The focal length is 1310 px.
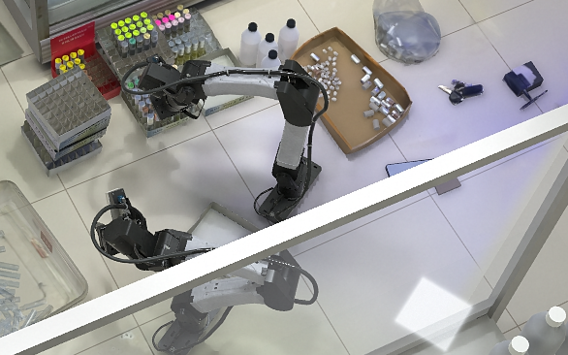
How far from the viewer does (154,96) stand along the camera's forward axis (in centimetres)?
304.8

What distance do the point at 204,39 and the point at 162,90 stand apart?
444 mm

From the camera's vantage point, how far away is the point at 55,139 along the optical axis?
3.036 metres

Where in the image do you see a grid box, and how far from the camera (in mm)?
(80, 103), 3061 mm

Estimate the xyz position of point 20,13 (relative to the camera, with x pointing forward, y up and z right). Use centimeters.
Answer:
(325.6, 41.0, -65.6)

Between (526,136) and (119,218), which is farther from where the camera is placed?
(119,218)

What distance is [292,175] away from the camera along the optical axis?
122.10 inches

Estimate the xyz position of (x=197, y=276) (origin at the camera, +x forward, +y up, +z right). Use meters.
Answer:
(1.963, -0.149, -0.130)

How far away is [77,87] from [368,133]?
75.7cm

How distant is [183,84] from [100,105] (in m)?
0.299

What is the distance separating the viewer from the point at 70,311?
1910 millimetres

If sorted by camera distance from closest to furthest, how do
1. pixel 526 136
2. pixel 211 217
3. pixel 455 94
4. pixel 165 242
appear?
pixel 526 136 < pixel 165 242 < pixel 211 217 < pixel 455 94

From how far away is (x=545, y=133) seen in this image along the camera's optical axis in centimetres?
217.6

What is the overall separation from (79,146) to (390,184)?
125.8 cm

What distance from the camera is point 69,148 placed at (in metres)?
3.119

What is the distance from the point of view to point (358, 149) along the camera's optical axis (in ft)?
10.874

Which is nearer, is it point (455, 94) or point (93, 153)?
point (93, 153)

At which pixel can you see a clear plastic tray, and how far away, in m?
(21,224), 3.110 m

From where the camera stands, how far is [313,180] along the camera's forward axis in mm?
3234
